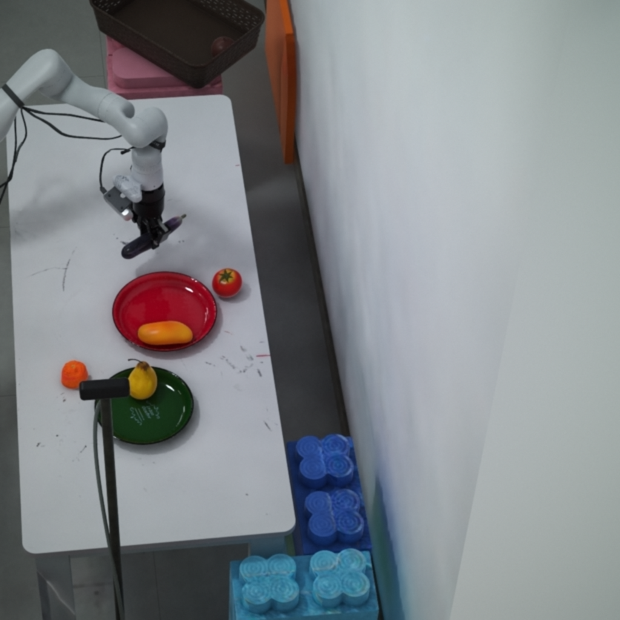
The actual distance between the spot at pixel (468,485) and the spot at pixel (84,387) is close to 2.3 feet.
The actual distance between the purple eggplant at (131,247) and the yellow pear at (141,389) is close to 1.3 feet.
The actual distance between the red fruit at (228,283) and the orange fruit at (72,369) is close to 1.5 feet.
